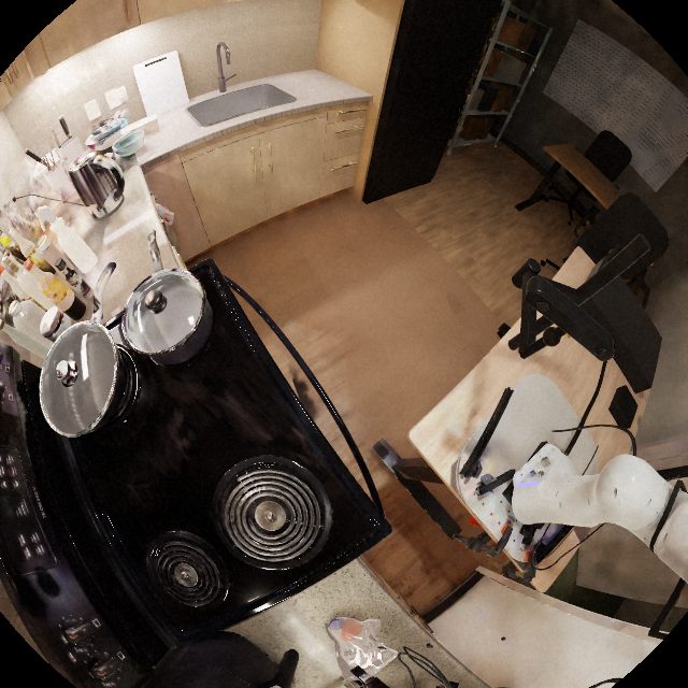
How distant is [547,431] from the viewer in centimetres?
69.9

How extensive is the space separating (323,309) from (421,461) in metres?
1.032

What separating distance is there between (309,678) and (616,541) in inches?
72.44

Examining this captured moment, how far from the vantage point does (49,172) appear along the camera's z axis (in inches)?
26.61

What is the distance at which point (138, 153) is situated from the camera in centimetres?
95.4

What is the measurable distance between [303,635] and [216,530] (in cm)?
32.1

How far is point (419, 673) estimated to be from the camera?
0.393 meters

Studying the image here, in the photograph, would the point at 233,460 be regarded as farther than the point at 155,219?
No

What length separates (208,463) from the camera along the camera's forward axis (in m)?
0.519

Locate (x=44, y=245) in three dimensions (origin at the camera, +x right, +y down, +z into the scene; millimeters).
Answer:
(-891, -293, 538)

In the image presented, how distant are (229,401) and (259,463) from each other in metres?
0.140

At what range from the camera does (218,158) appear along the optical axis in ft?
3.899

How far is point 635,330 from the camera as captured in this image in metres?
0.789

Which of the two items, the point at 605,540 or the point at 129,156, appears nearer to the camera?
the point at 129,156

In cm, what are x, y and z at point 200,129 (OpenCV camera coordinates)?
(-66.8, -99.8, 103.4)

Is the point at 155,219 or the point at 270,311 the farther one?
the point at 270,311

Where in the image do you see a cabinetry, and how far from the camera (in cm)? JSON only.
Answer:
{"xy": [272, 146], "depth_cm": 132.0}

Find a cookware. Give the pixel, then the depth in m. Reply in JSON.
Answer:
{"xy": [182, 297], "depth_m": 0.522}

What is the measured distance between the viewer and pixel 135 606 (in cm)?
34.5
